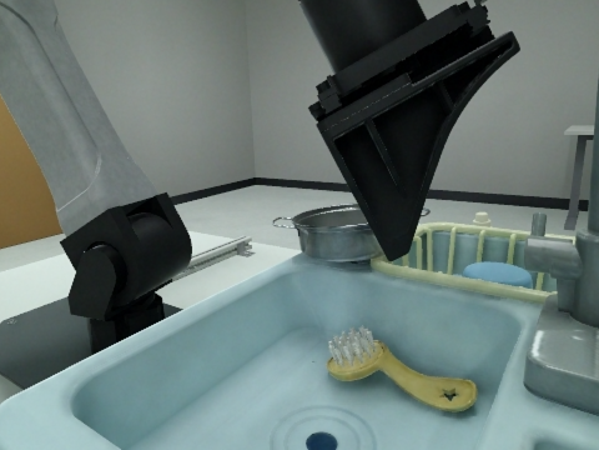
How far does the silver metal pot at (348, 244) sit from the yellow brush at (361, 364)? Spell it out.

Eighty-seven millimetres

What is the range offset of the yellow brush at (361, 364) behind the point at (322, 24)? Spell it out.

Fifty-three millimetres

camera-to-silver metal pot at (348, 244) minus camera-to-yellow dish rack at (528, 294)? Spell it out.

Sixty millimetres

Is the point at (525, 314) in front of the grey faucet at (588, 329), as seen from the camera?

No

